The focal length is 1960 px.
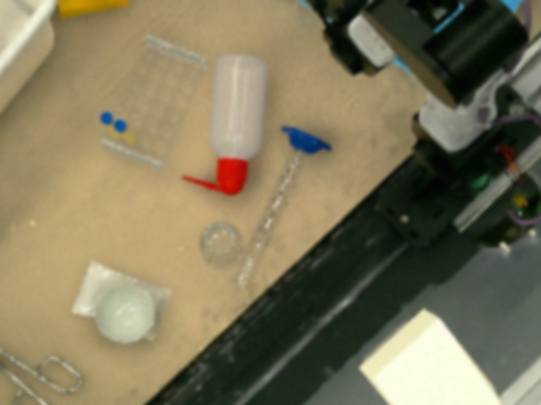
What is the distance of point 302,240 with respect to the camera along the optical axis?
2.12 metres

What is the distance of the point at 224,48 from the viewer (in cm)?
217.1

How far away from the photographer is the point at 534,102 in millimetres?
2153

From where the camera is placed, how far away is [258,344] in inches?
82.58

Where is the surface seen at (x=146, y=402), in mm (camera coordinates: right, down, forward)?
(-132, 214, 2093)

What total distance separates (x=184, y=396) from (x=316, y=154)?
30.1 cm

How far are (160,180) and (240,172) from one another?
0.323 feet

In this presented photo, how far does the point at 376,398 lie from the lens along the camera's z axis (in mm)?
2079

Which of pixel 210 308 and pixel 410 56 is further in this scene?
pixel 210 308

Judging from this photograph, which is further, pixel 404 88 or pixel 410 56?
pixel 404 88

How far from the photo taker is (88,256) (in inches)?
83.76

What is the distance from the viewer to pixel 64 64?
2.17m

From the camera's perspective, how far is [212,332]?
210.7 centimetres

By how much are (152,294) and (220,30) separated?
305 millimetres

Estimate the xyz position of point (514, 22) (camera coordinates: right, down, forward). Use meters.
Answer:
(0.215, -0.158, 1.733)

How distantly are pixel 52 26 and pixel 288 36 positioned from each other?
10.32 inches
